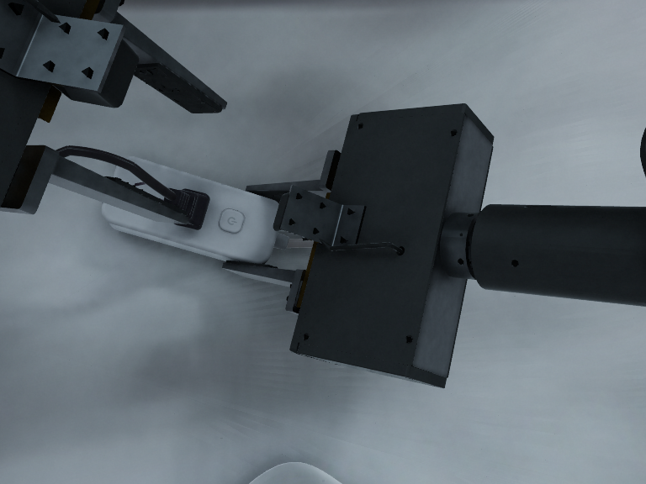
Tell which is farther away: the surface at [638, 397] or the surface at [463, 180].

the surface at [638, 397]

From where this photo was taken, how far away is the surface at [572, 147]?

21.1 inches

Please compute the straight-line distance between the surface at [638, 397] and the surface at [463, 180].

12.0 inches

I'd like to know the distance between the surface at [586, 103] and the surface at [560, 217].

12.3 inches

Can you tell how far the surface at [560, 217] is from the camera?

11.2 inches

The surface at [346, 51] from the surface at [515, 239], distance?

10.7 inches

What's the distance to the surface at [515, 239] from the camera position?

11.5 inches

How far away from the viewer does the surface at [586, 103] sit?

21.5 inches

